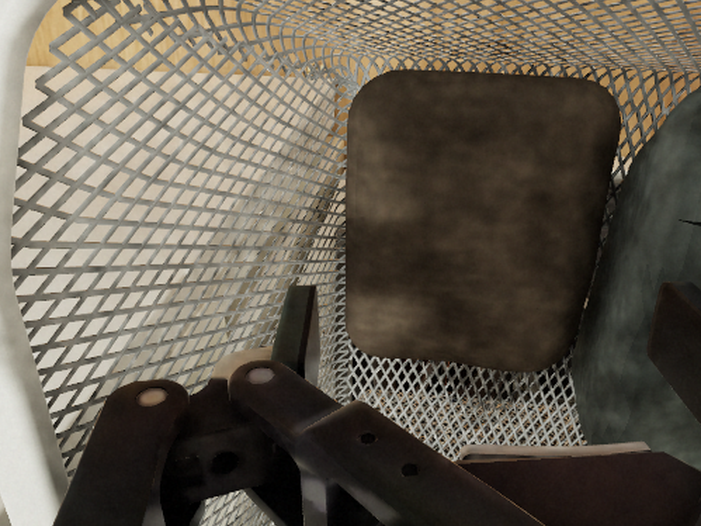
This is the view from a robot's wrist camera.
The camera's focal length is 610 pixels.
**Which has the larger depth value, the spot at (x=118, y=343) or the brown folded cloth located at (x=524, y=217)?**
The spot at (x=118, y=343) is more distant.

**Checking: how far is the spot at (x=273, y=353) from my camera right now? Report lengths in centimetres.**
Around 12.2 centimetres.

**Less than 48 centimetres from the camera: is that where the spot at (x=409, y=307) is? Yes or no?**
yes

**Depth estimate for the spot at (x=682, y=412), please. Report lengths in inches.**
About 7.5 inches.

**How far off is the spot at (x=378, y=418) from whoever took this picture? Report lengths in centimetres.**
9.2 centimetres or so.

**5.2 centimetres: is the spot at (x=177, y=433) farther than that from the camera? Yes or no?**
yes

